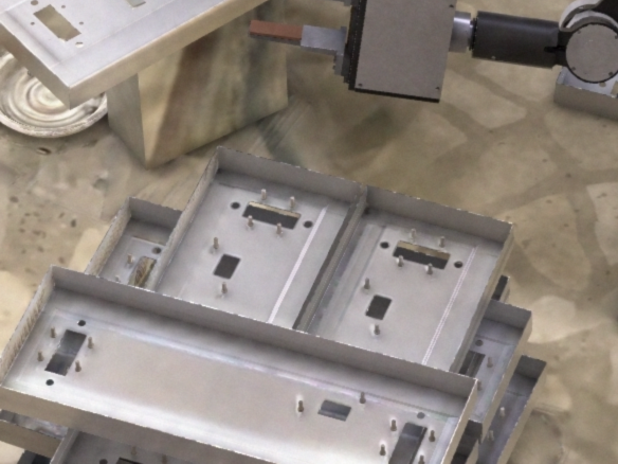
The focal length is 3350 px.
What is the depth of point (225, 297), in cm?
285.9
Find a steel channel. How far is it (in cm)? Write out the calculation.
Position in the image: (201, 412)
Edges: (12, 333), (454, 452)
Size in the image = √((454 − 12)² + (452 − 333)²) = 458 px
Real size ≈ 38.6 cm
Depth = focal length × real size / size in the image = 3350 × 38.6 / 458 = 282.3 cm
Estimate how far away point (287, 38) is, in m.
2.953
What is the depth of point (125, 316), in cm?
280.4
